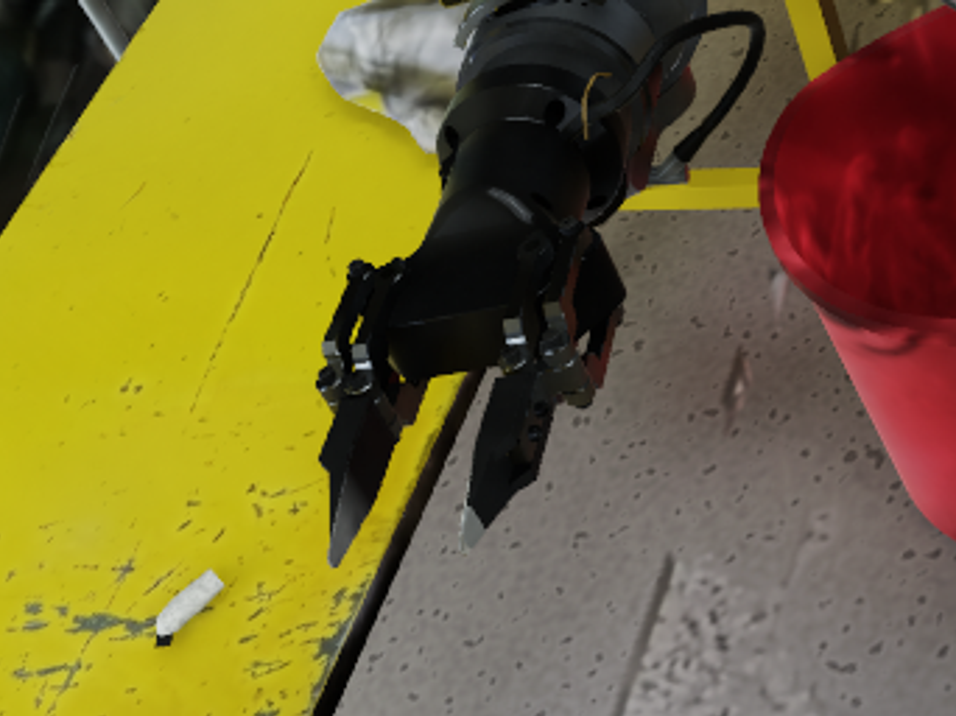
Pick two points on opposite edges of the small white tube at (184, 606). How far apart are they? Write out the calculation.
Physical size ≈ 3.8 cm
Endpoints: (156, 638), (214, 574)
Size in the image = √((214 − 156)² + (638 − 574)²) = 86 px
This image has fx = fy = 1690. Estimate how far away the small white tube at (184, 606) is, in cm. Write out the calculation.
Distance = focal length × physical size / size in the image = 1690 × 3.8 / 86 = 74.7 cm
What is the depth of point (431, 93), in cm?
89.3
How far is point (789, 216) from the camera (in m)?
1.17
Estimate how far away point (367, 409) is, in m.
0.52
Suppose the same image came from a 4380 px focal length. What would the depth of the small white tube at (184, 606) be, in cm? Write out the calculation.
Distance = focal length × physical size / size in the image = 4380 × 3.8 / 86 = 193.5 cm
